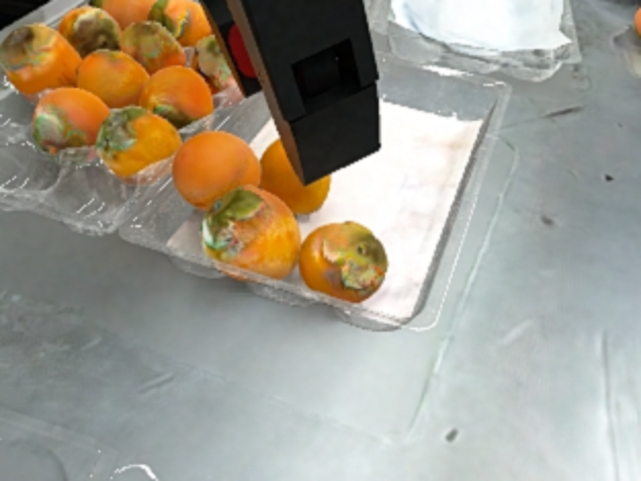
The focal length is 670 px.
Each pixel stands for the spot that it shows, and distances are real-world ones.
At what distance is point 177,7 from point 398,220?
21.6 centimetres

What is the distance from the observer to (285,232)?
1.019 feet

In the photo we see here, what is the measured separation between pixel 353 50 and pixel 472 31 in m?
0.333

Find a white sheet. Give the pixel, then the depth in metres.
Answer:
(515, 15), 0.570 metres

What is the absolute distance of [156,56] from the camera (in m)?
0.430

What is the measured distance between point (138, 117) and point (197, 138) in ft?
0.148

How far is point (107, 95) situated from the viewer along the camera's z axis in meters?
0.400

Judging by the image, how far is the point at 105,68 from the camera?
399mm

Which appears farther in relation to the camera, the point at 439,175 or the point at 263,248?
the point at 439,175

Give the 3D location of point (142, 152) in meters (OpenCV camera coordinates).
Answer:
(-0.091, -0.046, 0.353)

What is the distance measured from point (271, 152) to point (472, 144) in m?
0.144

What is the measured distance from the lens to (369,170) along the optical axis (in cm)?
40.4

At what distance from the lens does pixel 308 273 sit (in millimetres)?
307

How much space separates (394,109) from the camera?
459 millimetres

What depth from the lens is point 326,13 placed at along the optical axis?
9.07 inches

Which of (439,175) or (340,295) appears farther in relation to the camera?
(439,175)

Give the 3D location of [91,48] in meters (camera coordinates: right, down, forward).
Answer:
(-0.146, -0.123, 0.439)

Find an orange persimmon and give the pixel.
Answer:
(146, 132)
